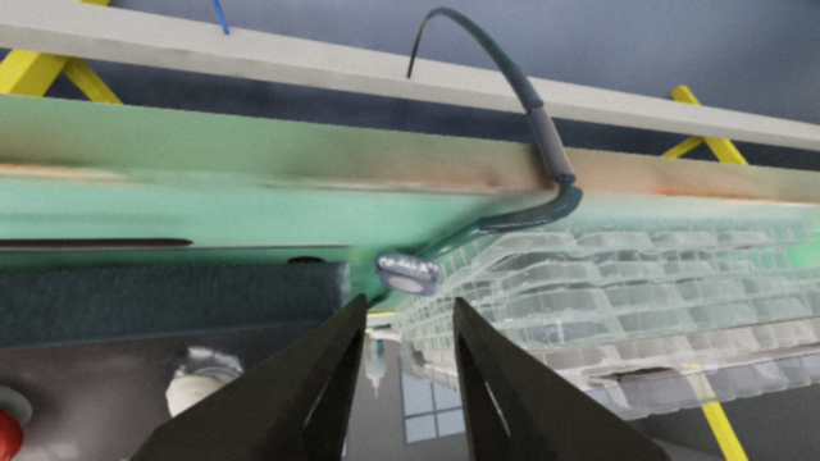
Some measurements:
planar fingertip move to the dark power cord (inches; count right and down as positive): +2.1, -3.3
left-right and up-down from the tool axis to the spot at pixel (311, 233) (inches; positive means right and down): -1.8, -1.1
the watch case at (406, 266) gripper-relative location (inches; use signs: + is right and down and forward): -0.1, -0.1, +1.0
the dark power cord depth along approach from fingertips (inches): 1.6
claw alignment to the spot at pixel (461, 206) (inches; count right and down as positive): +0.9, -1.7
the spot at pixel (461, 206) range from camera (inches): 4.3
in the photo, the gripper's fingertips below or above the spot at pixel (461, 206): below
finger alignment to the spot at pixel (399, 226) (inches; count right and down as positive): -0.2, -1.2
